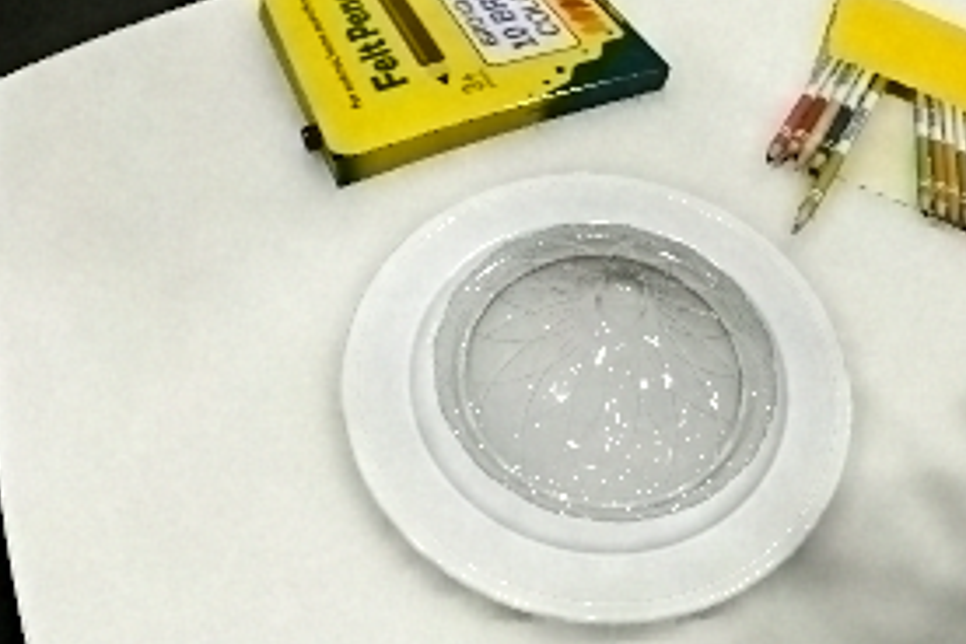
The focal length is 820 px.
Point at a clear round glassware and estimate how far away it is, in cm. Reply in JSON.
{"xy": [628, 404], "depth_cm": 26.6}
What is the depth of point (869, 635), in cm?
27.0
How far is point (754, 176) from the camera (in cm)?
36.3
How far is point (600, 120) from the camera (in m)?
0.369
